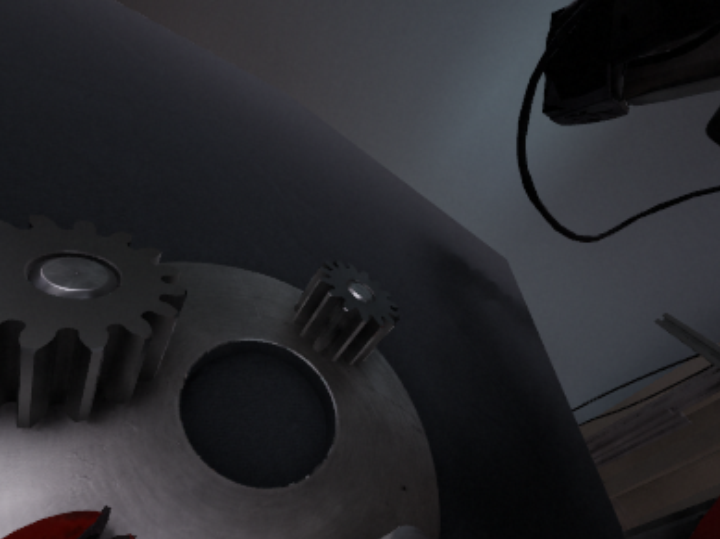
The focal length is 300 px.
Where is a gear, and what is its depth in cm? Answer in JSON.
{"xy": [49, 352], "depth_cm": 5.4}
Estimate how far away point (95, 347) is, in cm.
5.6
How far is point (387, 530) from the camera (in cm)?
8.7
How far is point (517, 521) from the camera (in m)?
0.13
